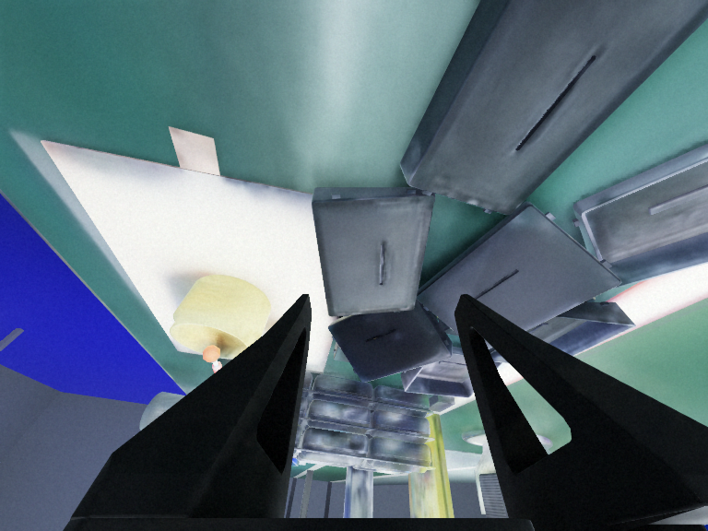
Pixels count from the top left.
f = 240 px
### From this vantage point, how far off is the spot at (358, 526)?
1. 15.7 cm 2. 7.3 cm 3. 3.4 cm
3

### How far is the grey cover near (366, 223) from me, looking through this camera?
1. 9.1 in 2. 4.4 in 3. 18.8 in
2

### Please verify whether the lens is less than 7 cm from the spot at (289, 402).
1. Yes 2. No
2

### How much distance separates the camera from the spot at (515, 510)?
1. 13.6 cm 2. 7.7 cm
2

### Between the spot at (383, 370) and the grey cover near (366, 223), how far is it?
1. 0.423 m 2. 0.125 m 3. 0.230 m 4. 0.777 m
2

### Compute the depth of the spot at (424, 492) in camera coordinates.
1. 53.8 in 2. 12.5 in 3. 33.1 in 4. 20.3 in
2

